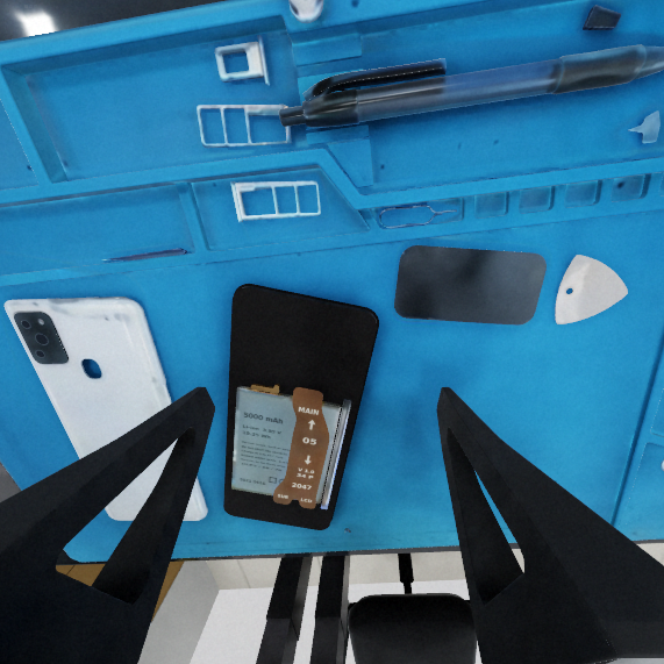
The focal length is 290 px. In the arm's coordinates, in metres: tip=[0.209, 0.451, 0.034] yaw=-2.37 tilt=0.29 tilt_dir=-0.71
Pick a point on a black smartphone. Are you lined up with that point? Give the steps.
Black smartphone: pixel (302, 411)
Going straight down, the gripper lands at: (335, 356)
Error right in the picture: about -0.019 m
Error up in the picture: about -0.033 m
Picture right, in the arm's axes = (cos(yaw), sin(yaw)) = (cos(-2.37), sin(-2.37)) = (-0.717, -0.697)
Picture up, in the arm's axes = (-sin(yaw), cos(yaw)) = (0.697, -0.717)
Move = error right * picture right + error up * picture up = -0.019 * (-0.717, -0.697) + (-0.033) * (0.697, -0.717) = (-0.009, 0.037) m
Target = tip + move = (0.209, 0.451) + (-0.009, 0.037) = (0.200, 0.488) m
Distance to move = sqrt((-0.009)^2 + 0.037^2) = 0.038 m
Lined up (within 0.02 m)? 0.038 >= 0.02, so no
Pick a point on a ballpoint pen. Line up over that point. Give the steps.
Ballpoint pen: pixel (572, 69)
Going straight down, the gripper lands at: (335, 356)
Error right in the picture: about 0.088 m
Error up in the picture: about 0.116 m
Picture right, in the arm's axes = (cos(yaw), sin(yaw)) = (cos(-2.37), sin(-2.37)) = (-0.717, -0.697)
Picture up, in the arm's axes = (-sin(yaw), cos(yaw)) = (0.697, -0.717)
Move = error right * picture right + error up * picture up = 0.088 * (-0.717, -0.697) + 0.116 * (0.697, -0.717) = (0.018, -0.145) m
Target = tip + move = (0.209, 0.451) + (0.018, -0.145) = (0.227, 0.306) m
Distance to move = sqrt(0.018^2 + (-0.145)^2) = 0.146 m
Lined up before the move (within 0.02 m)? 0.146 >= 0.02, so no
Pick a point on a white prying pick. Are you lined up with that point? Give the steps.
White prying pick: pixel (602, 293)
Going straight down, the gripper lands at: (335, 356)
Error right in the picture: about 0.130 m
Error up in the picture: about 0.033 m
Picture right, in the arm's axes = (cos(yaw), sin(yaw)) = (cos(-2.37), sin(-2.37)) = (-0.717, -0.697)
Picture up, in the arm's axes = (-sin(yaw), cos(yaw)) = (0.697, -0.717)
Move = error right * picture right + error up * picture up = 0.130 * (-0.717, -0.697) + 0.033 * (0.697, -0.717) = (-0.070, -0.114) m
Target = tip + move = (0.209, 0.451) + (-0.070, -0.114) = (0.139, 0.337) m
Distance to move = sqrt((-0.070)^2 + (-0.114)^2) = 0.134 m
Lined up (within 0.02 m)? 0.134 >= 0.02, so no
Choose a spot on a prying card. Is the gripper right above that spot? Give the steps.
Prying card: pixel (478, 276)
Going straight down, the gripper lands at: (335, 356)
Error right in the picture: about 0.069 m
Error up in the picture: about 0.041 m
Picture right, in the arm's axes = (cos(yaw), sin(yaw)) = (cos(-2.37), sin(-2.37)) = (-0.717, -0.697)
Picture up, in the arm's axes = (-sin(yaw), cos(yaw)) = (0.697, -0.717)
Move = error right * picture right + error up * picture up = 0.069 * (-0.717, -0.697) + 0.041 * (0.697, -0.717) = (-0.021, -0.077) m
Target = tip + move = (0.209, 0.451) + (-0.021, -0.077) = (0.188, 0.374) m
Distance to move = sqrt((-0.021)^2 + (-0.077)^2) = 0.080 m
Lined up (within 0.02 m)? 0.080 >= 0.02, so no
